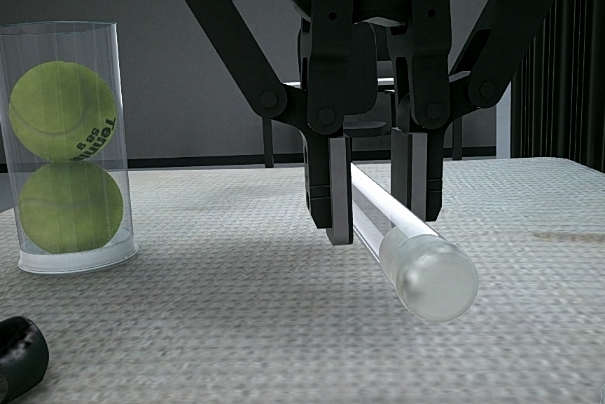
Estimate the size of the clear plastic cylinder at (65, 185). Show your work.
True span: about 15.2 cm
Edges: (50, 21), (74, 274)
Span in pixels = sqrt((74 - 50)^2 + (274 - 21)^2) = 254 px
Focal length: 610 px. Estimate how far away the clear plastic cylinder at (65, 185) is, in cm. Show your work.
Distance = focal length * true span / span in pixels = 610 * 15.2 / 254 = 36.5 cm
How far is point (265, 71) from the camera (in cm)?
18.8
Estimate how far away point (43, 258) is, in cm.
37.8
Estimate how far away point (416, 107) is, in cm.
19.6
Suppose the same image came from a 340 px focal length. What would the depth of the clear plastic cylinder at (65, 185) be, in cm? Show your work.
Distance = focal length * true span / span in pixels = 340 * 15.2 / 254 = 20.3 cm
